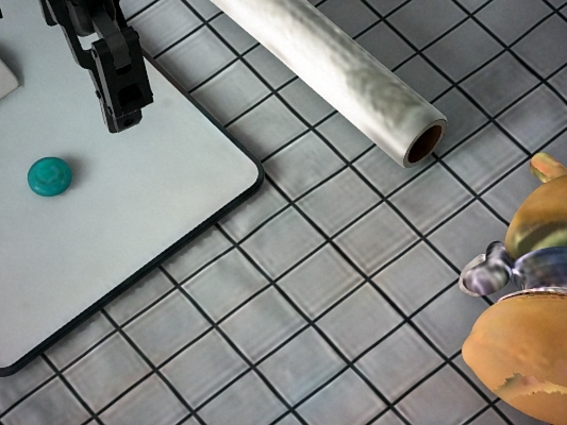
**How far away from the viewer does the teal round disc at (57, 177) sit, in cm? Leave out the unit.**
119.0

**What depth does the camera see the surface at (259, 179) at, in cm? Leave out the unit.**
119.5

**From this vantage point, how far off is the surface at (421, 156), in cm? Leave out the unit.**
120.1

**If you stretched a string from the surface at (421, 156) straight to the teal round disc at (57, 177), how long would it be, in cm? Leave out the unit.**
23.8

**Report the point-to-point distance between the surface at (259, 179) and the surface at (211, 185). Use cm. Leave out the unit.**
3.2

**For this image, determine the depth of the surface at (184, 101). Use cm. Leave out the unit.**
122.9

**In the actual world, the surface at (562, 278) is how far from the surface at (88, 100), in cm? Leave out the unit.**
34.9

